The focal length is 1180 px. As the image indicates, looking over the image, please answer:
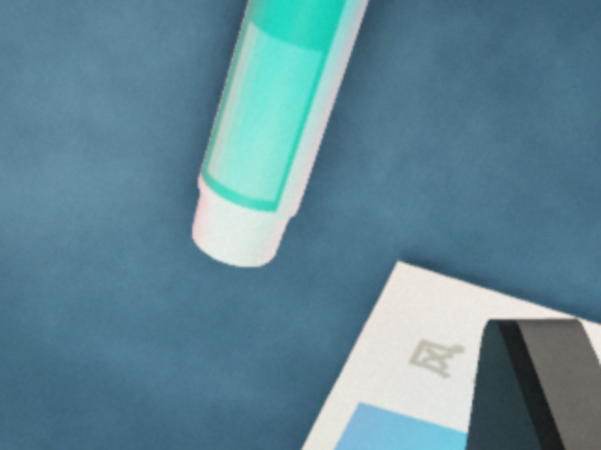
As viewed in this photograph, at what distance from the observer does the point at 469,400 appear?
0.213 metres

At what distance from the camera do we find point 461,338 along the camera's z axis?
0.677 feet

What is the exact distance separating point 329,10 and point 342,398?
7.9cm

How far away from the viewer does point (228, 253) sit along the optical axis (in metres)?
0.180

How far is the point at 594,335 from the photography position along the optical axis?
0.207m

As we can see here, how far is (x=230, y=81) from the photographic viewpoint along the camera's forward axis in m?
0.171

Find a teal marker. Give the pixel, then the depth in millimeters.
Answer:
(292, 92), 166 millimeters

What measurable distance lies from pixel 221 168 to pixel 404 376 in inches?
2.29

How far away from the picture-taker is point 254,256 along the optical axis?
0.595 feet

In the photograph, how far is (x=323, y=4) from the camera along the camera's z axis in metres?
0.160

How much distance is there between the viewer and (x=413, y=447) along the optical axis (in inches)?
8.60

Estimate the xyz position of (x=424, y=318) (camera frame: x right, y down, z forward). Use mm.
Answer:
(21, 16, 204)

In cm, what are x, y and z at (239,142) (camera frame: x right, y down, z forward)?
(-0.9, -1.2, 17.1)
